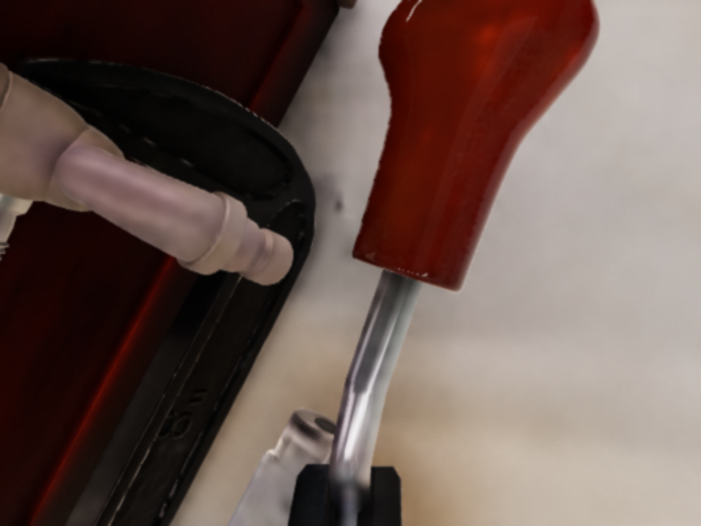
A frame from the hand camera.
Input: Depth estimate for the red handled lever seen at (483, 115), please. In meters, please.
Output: The camera is 0.095 m from the red handled lever seen at (483, 115).
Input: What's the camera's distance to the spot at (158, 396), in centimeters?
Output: About 20.7 cm.
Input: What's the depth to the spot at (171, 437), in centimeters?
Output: Estimated at 22.4 cm.
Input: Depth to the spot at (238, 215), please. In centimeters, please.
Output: The spot at (238, 215) sits about 11.8 cm away.
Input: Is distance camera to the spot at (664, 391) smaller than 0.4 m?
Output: yes
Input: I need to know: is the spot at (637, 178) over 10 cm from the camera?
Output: yes
